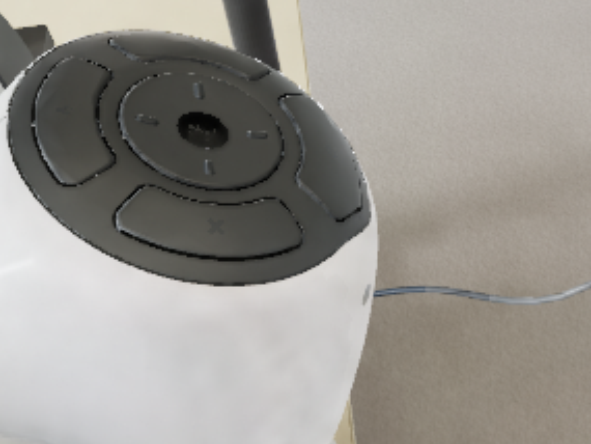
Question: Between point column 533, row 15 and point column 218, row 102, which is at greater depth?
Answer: point column 533, row 15

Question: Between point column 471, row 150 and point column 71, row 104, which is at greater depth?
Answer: point column 471, row 150

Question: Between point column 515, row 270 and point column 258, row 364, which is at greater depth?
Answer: point column 515, row 270

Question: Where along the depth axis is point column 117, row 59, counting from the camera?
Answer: about 16.5cm

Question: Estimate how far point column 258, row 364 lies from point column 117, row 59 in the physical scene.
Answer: about 6.5cm

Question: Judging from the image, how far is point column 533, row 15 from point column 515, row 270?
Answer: about 81.4cm

